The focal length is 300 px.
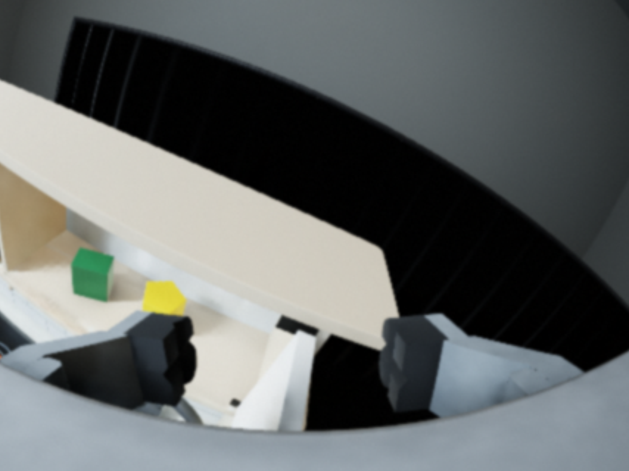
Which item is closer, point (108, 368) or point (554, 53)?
point (108, 368)

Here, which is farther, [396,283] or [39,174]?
[396,283]

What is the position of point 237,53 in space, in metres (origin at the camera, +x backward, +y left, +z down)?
(-1.239, 0.363, -0.872)

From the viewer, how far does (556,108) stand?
1.212m

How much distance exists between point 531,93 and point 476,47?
40.0 cm

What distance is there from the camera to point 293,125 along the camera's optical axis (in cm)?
93.7

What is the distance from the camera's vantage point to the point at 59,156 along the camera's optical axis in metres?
0.158

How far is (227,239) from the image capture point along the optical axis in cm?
18.0

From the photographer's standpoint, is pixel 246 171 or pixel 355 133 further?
pixel 246 171

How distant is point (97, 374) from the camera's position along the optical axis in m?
0.045

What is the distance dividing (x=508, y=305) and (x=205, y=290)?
1.218 meters

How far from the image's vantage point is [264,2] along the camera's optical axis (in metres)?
1.115

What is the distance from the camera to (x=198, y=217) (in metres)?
0.184

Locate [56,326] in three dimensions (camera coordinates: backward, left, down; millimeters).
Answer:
(-358, 424, 156)

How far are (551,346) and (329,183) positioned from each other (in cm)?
116.9

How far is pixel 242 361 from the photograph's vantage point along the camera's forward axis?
0.264m

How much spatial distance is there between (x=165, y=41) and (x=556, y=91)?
1893mm
